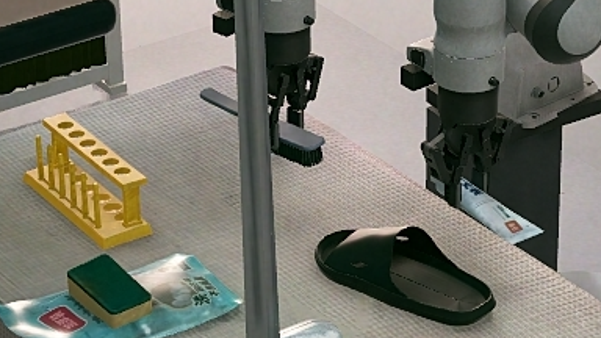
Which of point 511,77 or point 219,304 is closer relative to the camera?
point 219,304

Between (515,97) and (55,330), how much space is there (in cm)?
80.7

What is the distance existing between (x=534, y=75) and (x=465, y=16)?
0.558 m

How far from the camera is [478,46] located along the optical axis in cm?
313.4

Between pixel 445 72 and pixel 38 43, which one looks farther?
pixel 38 43

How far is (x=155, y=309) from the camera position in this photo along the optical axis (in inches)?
126.90

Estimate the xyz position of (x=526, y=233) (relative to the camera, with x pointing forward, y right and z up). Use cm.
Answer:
(320.6, 28.0, -8.0)

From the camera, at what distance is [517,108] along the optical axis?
11.962ft

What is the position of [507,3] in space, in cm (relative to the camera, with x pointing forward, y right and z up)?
(314.4, 25.1, 20.0)

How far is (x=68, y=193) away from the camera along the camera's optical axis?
3507 millimetres

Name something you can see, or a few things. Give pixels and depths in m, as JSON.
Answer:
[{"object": "light blue sponge packet", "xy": [50, 316], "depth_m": 3.230}, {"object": "black slipper", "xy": [343, 258], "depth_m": 3.311}, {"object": "blue-grey brush", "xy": [305, 141], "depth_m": 3.313}, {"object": "white toothpaste tube", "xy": [498, 219], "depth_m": 3.222}, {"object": "yellow test tube rack", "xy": [57, 180], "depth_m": 3.540}]

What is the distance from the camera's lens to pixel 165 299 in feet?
10.634

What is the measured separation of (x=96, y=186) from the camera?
3.392 meters

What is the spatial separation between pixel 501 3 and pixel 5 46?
1567 mm

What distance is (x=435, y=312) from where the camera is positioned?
3221 mm

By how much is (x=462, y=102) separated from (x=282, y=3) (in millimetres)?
256

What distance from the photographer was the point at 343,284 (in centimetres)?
330.7

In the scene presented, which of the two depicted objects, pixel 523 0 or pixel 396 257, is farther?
pixel 396 257
